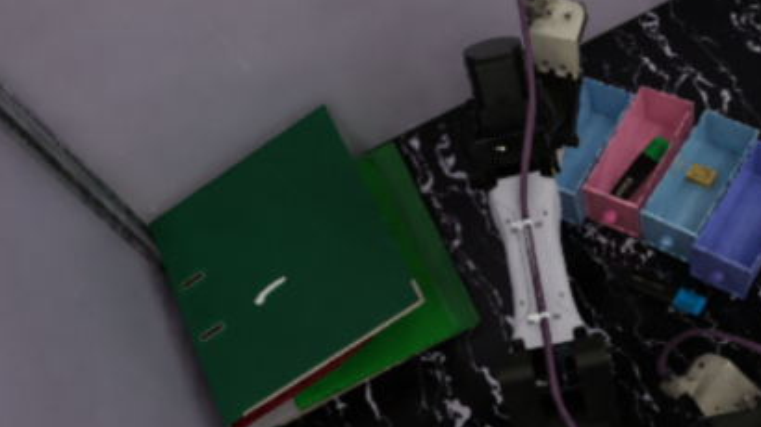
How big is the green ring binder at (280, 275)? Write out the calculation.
True span ≈ 34.0 cm
Opposite edges: (187, 324), (422, 202)
Span in pixels = √((422 − 187)² + (324 − 202)²) = 265 px
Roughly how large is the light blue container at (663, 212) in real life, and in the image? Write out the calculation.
True span ≈ 19.0 cm
Opposite edges: (659, 248), (729, 118)
Span in pixels = √((729 − 659)² + (248 − 118)²) = 148 px
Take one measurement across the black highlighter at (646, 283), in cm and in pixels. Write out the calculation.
True span ≈ 7.0 cm
Opposite edges: (623, 274), (675, 296)
Span in pixels = √((675 − 623)² + (296 − 274)²) = 56 px
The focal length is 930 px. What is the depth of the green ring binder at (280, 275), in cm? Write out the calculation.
Depth = focal length × true span / span in pixels = 930 × 34.0 / 265 = 119.3 cm
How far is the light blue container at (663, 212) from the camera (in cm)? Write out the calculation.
Depth = focal length × true span / span in pixels = 930 × 19.0 / 148 = 119.4 cm
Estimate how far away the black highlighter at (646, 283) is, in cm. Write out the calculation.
Depth = focal length × true span / span in pixels = 930 × 7.0 / 56 = 116.2 cm
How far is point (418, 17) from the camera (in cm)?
115.9
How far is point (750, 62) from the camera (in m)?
1.277
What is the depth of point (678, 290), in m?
1.141
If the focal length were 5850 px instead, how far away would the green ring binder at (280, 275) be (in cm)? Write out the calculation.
Depth = focal length × true span / span in pixels = 5850 × 34.0 / 265 = 750.6 cm
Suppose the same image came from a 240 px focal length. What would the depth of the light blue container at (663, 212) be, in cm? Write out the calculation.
Depth = focal length × true span / span in pixels = 240 × 19.0 / 148 = 30.8 cm
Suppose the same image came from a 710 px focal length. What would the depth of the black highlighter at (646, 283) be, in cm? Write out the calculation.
Depth = focal length × true span / span in pixels = 710 × 7.0 / 56 = 88.8 cm
